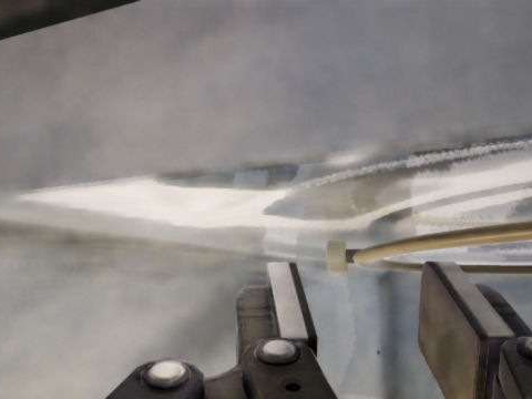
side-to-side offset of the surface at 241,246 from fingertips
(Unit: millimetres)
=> 25 mm to the left
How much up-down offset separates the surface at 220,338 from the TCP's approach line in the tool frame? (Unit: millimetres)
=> 37 mm down
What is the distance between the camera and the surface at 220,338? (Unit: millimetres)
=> Around 224 mm
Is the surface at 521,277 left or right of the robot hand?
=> Right
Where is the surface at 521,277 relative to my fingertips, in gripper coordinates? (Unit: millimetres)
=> 106 mm to the right / 64 mm down / 156 mm forward
